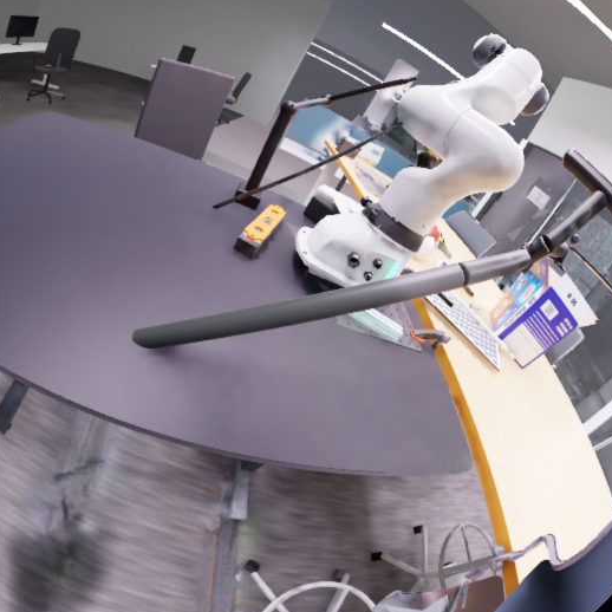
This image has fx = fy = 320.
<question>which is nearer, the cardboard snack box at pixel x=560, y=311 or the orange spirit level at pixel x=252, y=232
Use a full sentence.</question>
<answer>Between the cardboard snack box at pixel x=560, y=311 and the orange spirit level at pixel x=252, y=232, the one closer to the camera is the orange spirit level.</answer>
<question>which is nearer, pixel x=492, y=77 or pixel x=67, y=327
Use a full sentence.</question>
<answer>Between pixel x=492, y=77 and pixel x=67, y=327, the one closer to the camera is pixel x=67, y=327.</answer>
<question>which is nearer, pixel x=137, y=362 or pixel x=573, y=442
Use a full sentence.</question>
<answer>Between pixel x=137, y=362 and pixel x=573, y=442, the one closer to the camera is pixel x=137, y=362.</answer>
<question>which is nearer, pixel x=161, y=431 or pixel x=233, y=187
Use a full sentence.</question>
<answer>Between pixel x=161, y=431 and pixel x=233, y=187, the one closer to the camera is pixel x=161, y=431.</answer>
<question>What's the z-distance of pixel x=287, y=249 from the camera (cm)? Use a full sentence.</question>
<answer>In camera coordinates, pixel x=287, y=249 has a depth of 64.0 cm.</answer>
